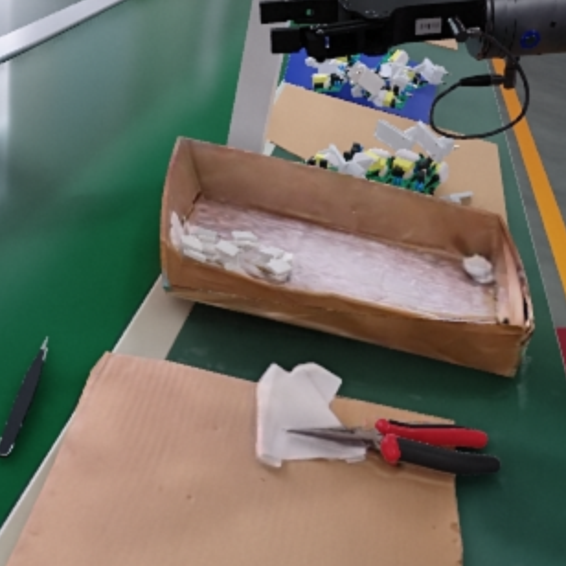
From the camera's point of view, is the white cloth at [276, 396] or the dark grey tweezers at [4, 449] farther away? white cloth
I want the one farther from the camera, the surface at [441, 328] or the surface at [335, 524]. surface at [441, 328]
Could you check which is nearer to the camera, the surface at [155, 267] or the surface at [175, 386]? surface at [175, 386]
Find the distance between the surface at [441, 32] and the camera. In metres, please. 0.592
